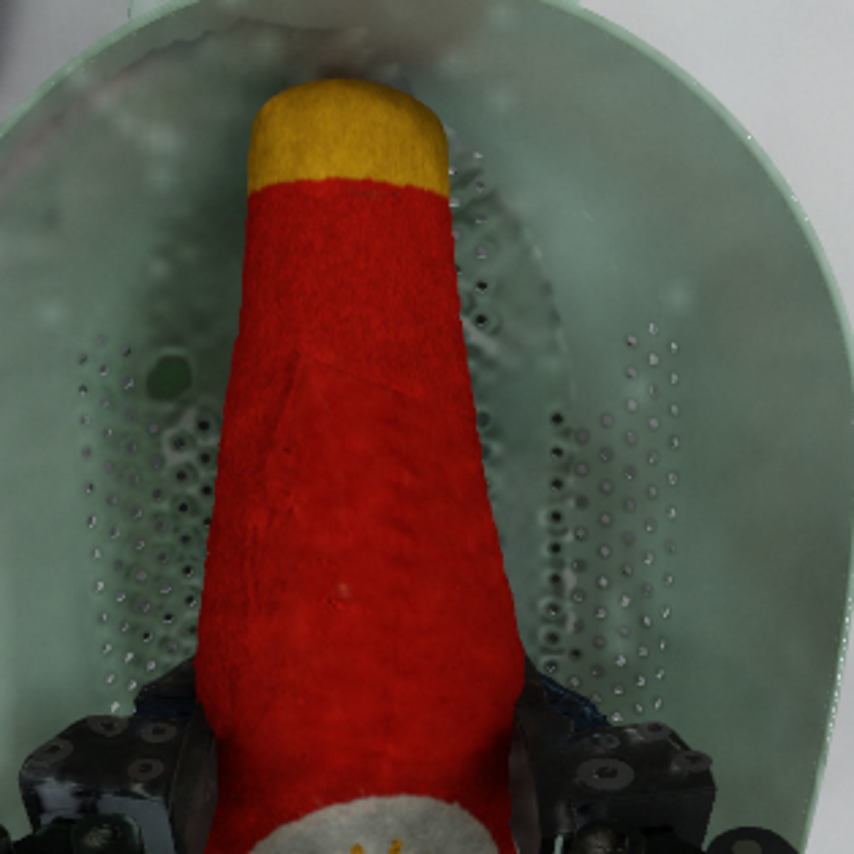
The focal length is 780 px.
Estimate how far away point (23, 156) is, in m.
0.128
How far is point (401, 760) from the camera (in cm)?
12.3
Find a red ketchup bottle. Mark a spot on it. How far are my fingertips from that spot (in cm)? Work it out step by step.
Where the fingertips would meet: at (366, 651), depth ≈ 17.5 cm
Red ketchup bottle: at (341, 830), depth ≈ 12.1 cm
Ahead = object depth − fingertip depth = 12.1 − 17.5 = -5.4 cm
Right of the fingertips ≈ -0.3 cm
Down from the fingertips ≈ 1.5 cm
Straight-line distance = √(ahead² + right² + down²) = √((-5.4)² + (-0.3)² + 1.5²) = 5.6 cm
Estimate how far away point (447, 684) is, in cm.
12.8
